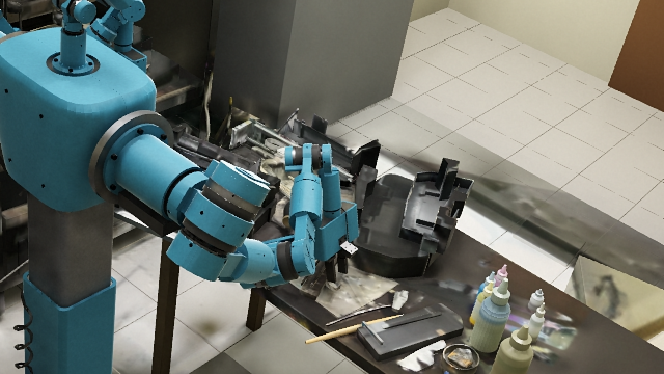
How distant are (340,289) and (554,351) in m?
0.517

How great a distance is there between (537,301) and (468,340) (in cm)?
22.4

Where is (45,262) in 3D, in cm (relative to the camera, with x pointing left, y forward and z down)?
(56.2, 184.5, 14.7)

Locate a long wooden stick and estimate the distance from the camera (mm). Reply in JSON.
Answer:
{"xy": [332, 335], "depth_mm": 2093}

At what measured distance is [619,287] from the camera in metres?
2.855

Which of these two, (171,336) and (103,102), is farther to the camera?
(171,336)

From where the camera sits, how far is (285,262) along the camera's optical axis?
185.0cm

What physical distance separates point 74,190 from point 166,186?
0.723 feet

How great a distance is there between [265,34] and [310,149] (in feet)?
6.014

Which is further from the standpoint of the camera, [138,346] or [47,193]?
[138,346]

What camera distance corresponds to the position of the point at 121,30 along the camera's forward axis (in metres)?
2.269

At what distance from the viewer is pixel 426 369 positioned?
2.069 meters

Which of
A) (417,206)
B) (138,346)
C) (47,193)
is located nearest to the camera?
(47,193)

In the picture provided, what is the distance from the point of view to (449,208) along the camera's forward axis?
2.331 meters

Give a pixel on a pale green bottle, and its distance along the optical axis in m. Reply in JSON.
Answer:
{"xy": [483, 334], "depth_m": 2.111}

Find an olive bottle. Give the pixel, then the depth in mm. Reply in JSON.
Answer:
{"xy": [508, 356], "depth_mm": 1999}

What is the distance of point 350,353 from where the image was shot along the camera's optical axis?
2.090 metres

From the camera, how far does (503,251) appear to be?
370.8cm

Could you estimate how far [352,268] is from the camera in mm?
2309

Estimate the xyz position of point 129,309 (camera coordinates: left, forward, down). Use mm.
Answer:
(669, 3105, 402)
